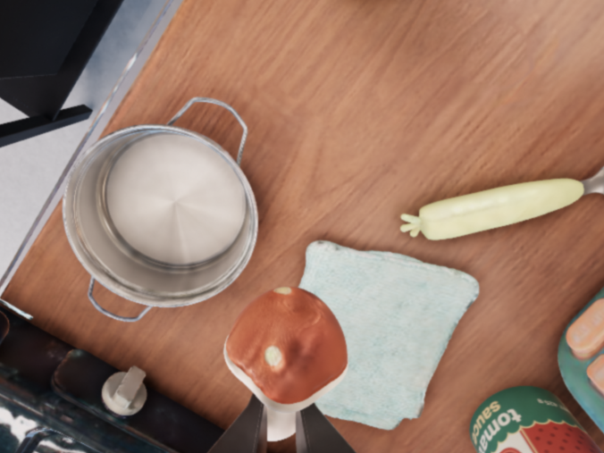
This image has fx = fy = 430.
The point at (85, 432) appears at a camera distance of 9.8 inches.
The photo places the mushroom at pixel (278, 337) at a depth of 6.4 inches.
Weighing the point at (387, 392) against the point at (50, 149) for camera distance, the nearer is the point at (387, 392).
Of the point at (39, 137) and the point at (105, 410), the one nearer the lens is the point at (105, 410).
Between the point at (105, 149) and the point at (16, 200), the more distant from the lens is the point at (16, 200).
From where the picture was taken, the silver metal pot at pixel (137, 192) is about 9.5 inches away.
